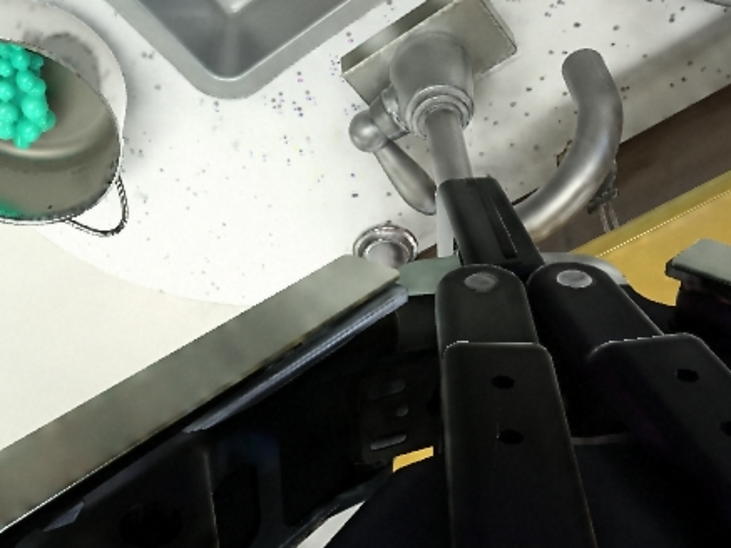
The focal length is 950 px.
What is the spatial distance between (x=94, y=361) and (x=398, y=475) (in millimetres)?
1563

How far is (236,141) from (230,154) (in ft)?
0.038

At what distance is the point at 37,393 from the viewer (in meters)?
1.637

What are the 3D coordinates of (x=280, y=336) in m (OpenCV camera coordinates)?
(-0.010, 0.007, 0.109)

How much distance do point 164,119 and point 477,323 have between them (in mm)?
501

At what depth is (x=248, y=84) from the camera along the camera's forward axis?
22.50 inches

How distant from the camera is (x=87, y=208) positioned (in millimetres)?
555

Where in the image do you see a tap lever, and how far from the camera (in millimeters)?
[417,194], 563 millimeters

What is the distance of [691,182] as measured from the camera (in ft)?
1.845

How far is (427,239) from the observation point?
668 millimetres

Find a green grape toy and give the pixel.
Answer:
[20,92]

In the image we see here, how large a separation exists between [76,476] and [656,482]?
0.057 metres

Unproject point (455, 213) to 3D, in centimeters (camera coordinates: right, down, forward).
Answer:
(1.5, -1.0, 15.5)

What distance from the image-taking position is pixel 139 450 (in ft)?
0.311

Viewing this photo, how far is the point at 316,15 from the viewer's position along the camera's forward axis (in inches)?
21.57

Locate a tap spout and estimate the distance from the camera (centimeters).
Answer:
(591, 77), 41.7 centimeters

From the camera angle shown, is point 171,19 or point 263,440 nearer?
point 263,440

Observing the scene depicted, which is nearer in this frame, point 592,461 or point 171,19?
point 592,461

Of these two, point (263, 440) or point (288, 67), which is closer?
point (263, 440)

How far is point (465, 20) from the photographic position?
0.533 metres
